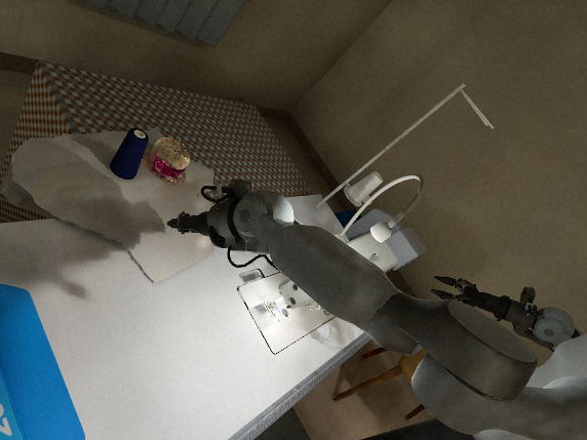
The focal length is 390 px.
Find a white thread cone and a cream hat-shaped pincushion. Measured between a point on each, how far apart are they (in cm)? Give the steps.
White thread cone: at (366, 183), depth ≈ 123.4 cm
Cream hat-shaped pincushion: at (160, 162), depth ≈ 91.6 cm
Gap in the image plane ≈ 58.8 cm
Depth gap = 123.4 − 91.6 = 31.8 cm
Straight-line distance = √(gap in the image plane² + depth gap²) = √(58.8² + 31.8²) = 66.8 cm
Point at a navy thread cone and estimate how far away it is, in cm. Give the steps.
Location: (132, 144)
Edges: (118, 177), (142, 130)
Size in pixels = √((142 − 118)² + (177 − 130)²) = 53 px
True size ≈ 11.4 cm
Distance from the camera = focal length × true size ÷ size in pixels = 390 × 11.4 ÷ 53 = 83.9 cm
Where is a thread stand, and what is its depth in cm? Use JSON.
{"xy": [368, 163], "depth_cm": 128.3}
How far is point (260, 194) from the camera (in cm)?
61.7
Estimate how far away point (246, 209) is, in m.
0.609
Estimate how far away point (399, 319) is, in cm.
45.3
